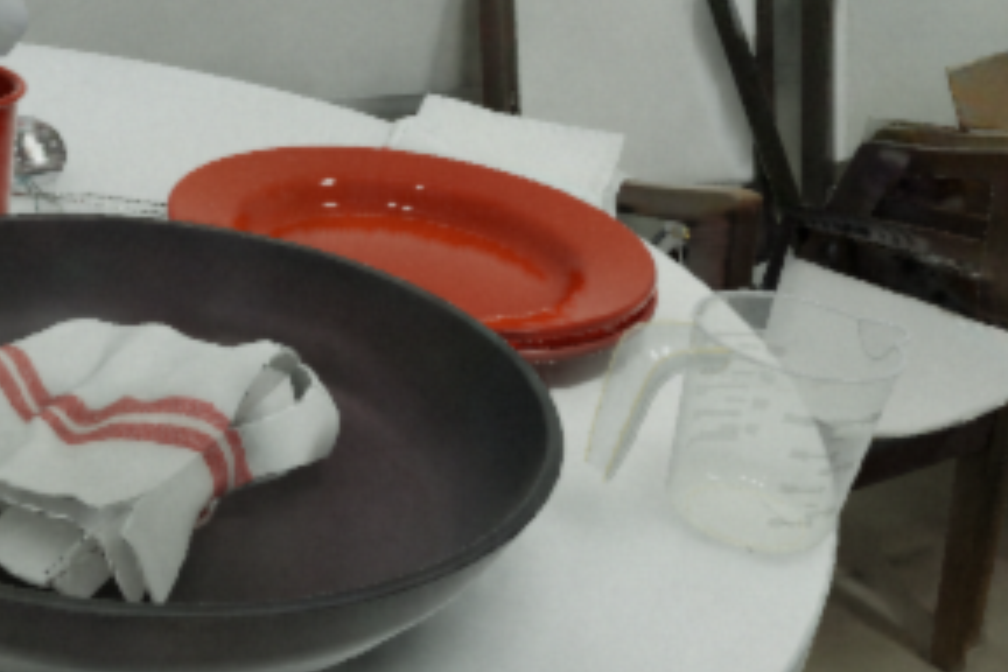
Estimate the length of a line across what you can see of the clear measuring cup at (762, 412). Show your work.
True size ≈ 10.5 cm
Opposite edges: (616, 347), (863, 457)
Size in the image = √((863 - 616)² + (457 - 347)²) = 270 px
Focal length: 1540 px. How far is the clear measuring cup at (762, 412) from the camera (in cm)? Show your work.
Depth = focal length × true size / size in the image = 1540 × 10.5 / 270 = 59.9 cm
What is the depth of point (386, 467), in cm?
63.8
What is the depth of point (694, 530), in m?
0.632
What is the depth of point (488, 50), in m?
1.704
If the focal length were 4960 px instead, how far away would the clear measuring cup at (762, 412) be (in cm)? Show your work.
Depth = focal length × true size / size in the image = 4960 × 10.5 / 270 = 192.9 cm
